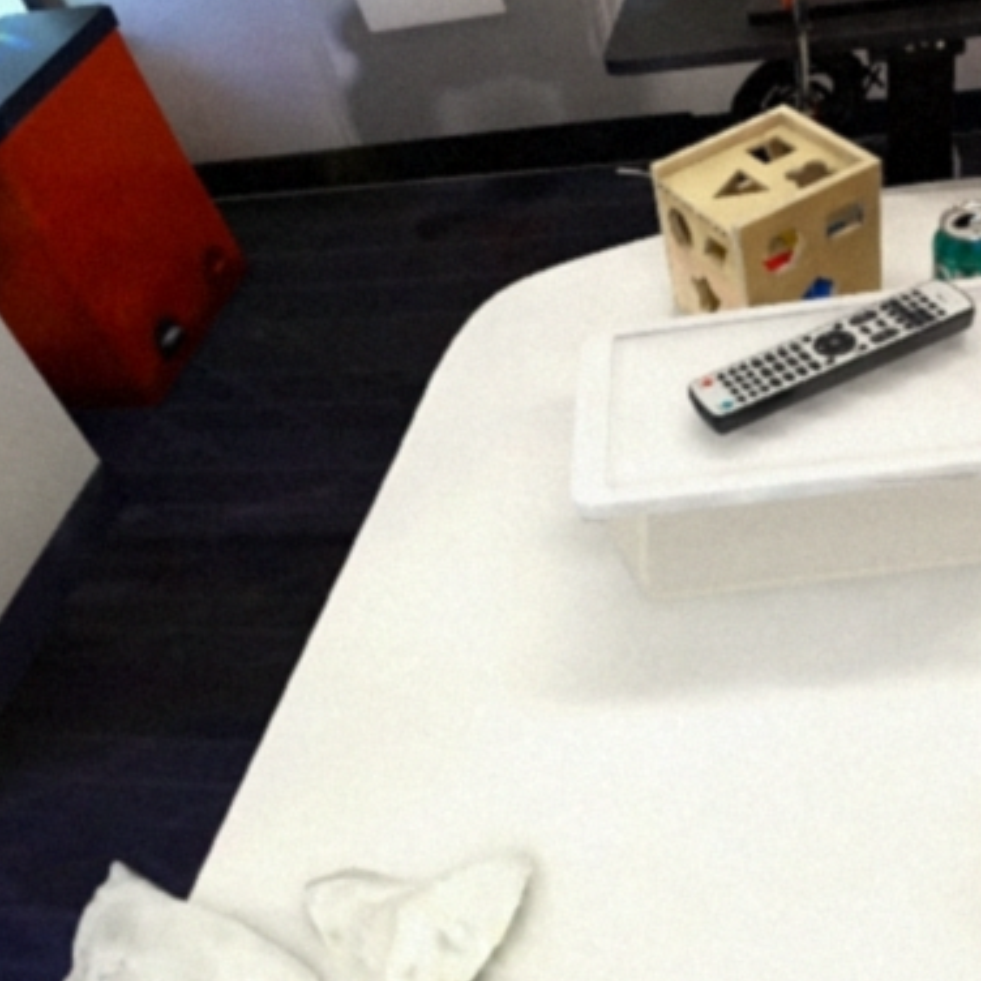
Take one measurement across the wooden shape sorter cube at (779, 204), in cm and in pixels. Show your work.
Actual span ≈ 19.5 cm
Edges: (660, 220), (881, 191)
Span in pixels = √((881 − 660)² + (220 − 191)²) = 223 px
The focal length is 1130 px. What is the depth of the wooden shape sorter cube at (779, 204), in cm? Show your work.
Distance from the camera = focal length × actual span ÷ span in pixels = 1130 × 19.5 ÷ 223 = 98.8 cm
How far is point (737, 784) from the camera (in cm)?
73.5
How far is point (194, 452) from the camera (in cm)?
232.4
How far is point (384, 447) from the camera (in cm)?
223.3
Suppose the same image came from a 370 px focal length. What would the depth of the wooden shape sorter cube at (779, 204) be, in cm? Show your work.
Distance from the camera = focal length × actual span ÷ span in pixels = 370 × 19.5 ÷ 223 = 32.4 cm
